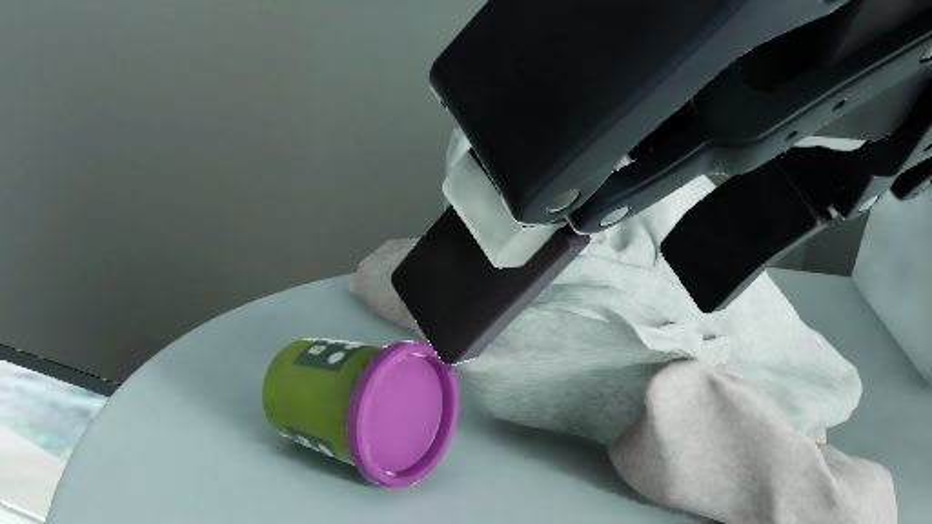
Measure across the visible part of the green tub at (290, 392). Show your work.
Physical size ≈ 3.8 cm
Edge pixels: (303, 443), (331, 340)
Size in the image = √((331 - 303)² + (443 - 340)²) = 107 px
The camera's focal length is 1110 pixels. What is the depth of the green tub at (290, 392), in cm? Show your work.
Distance from the camera = focal length × physical size / size in the image = 1110 × 3.8 / 107 = 39.4 cm
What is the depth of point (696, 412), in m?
0.37
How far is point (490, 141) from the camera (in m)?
0.15
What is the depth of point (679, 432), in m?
0.38
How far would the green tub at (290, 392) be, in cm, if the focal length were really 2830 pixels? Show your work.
Distance from the camera = focal length × physical size / size in the image = 2830 × 3.8 / 107 = 100.5 cm
